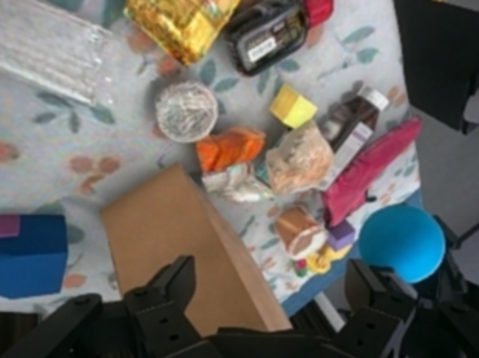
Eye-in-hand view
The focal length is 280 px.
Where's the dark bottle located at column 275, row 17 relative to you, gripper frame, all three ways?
0.1 in to the right; 6.8 in up; 5.2 in forward
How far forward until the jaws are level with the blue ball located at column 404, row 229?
approx. 1.8 in
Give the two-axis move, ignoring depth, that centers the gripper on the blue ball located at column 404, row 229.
3.6 in to the right; 0.4 in up
